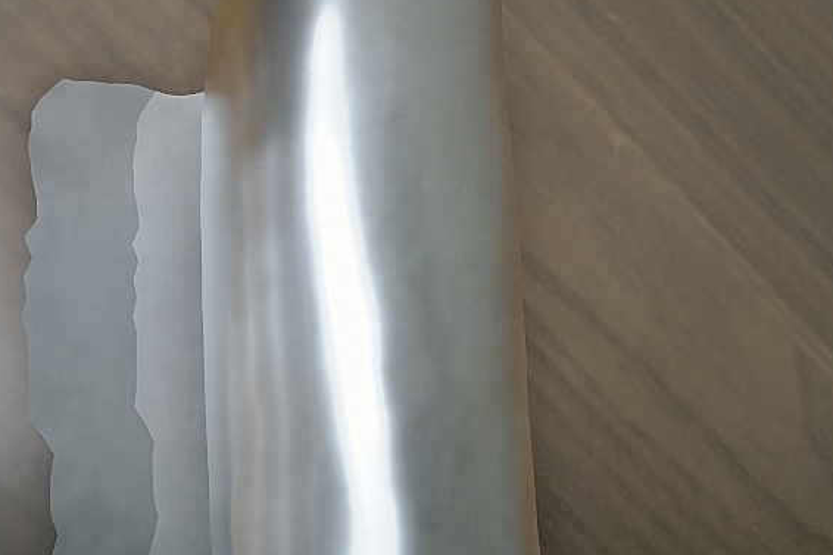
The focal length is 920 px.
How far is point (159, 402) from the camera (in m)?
0.161
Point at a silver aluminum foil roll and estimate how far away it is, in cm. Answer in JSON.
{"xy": [376, 401], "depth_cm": 12.5}
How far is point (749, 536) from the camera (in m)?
0.186
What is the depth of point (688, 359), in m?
0.191
